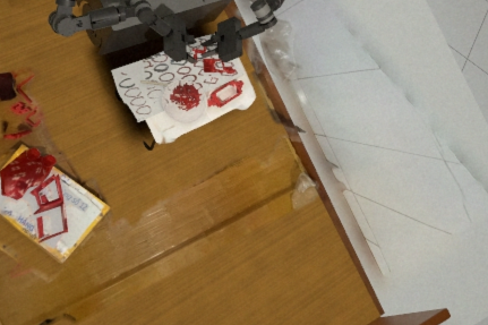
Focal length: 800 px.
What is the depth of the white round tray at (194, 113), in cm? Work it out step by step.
Actual size ≈ 17.5 cm
Edges: (162, 101), (207, 101)
Size in pixels = 207 − 162 = 45 px
Depth = focal length × actual size / size in pixels = 800 × 17.5 / 45 = 311.1 cm
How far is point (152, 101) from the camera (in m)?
3.045
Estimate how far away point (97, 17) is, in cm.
271.6
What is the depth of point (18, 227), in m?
2.879
